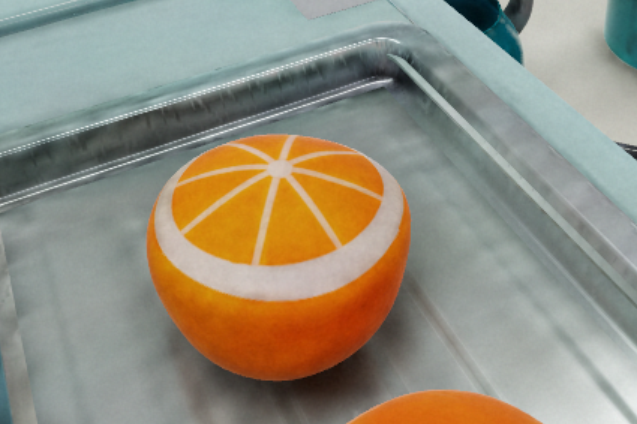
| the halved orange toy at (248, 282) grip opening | 53 mm |
